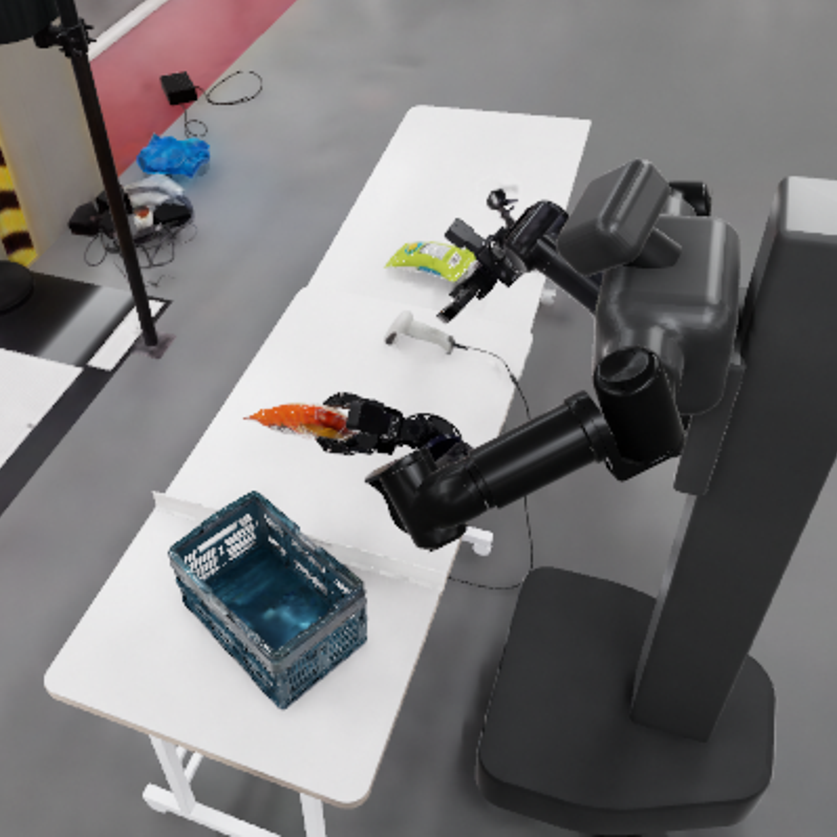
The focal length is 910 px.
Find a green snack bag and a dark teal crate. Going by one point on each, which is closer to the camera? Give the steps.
Green snack bag: at (454, 261), depth ~ 233.7 cm
Dark teal crate: at (290, 651), depth ~ 142.9 cm
Compare the depths: 142.9 < 233.7
Closer to the camera: dark teal crate
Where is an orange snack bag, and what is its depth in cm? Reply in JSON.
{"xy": [298, 418], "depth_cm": 165.7}
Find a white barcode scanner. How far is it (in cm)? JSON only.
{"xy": [401, 326], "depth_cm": 211.1}
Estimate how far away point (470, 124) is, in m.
2.98
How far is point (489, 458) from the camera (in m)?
1.14
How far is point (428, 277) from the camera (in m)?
2.42
